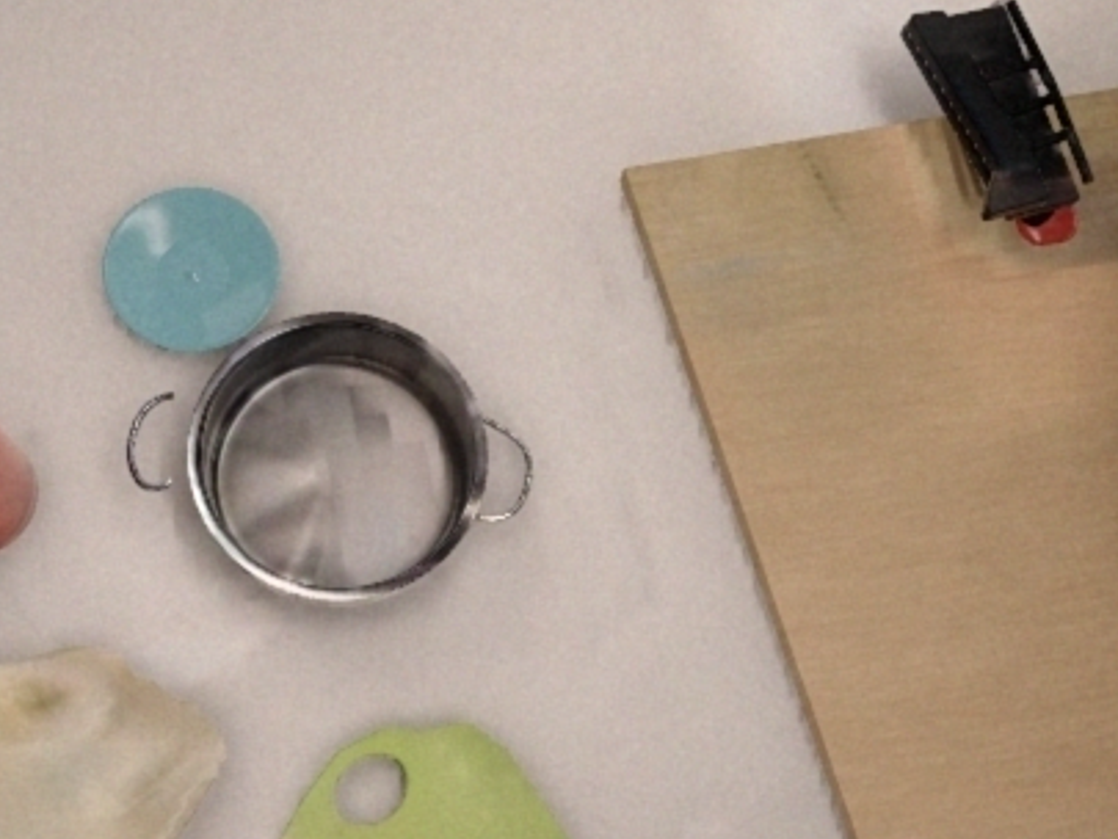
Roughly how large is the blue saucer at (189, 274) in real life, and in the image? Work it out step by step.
True size ≈ 6.1 cm
Edges: (102, 270), (281, 270)
Size in pixels = 281 - 102 = 179 px
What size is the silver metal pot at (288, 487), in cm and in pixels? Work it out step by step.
True size ≈ 9.7 cm
Edges: (232, 559), (452, 361)
Size in pixels = sqrt((452 - 232)^2 + (559 - 361)^2) = 296 px
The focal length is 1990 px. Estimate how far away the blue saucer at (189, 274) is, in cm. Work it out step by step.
Depth = focal length * true size / size in pixels = 1990 * 6.1 / 179 = 67.8 cm
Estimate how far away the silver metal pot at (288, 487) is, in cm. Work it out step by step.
Depth = focal length * true size / size in pixels = 1990 * 9.7 / 296 = 65.2 cm
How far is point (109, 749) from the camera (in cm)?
63.2
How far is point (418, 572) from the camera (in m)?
0.633
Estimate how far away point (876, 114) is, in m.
0.724
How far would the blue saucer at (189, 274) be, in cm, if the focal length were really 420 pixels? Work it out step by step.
Depth = focal length * true size / size in pixels = 420 * 6.1 / 179 = 14.3 cm
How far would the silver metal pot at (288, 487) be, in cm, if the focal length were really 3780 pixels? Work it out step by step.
Depth = focal length * true size / size in pixels = 3780 * 9.7 / 296 = 123.9 cm
